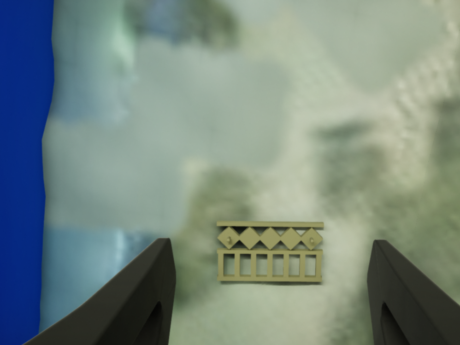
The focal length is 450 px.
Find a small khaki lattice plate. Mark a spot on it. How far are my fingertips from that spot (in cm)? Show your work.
Where the fingertips would meet: at (271, 257), depth: about 11.1 cm
Small khaki lattice plate: at (247, 237), depth: about 11.9 cm
Ahead = object depth - fingertip depth = 11.9 - 11.1 = 0.8 cm
Right of the fingertips: about -0.6 cm
Down from the fingertips: about -0.4 cm
Total distance = sqrt(ahead^2 + right^2 + down^2) = sqrt(0.8^2 + (-0.6)^2 + (-0.4)^2) = 1.1 cm
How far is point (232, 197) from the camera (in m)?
0.120
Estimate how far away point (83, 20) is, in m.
0.112
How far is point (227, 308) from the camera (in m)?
0.126
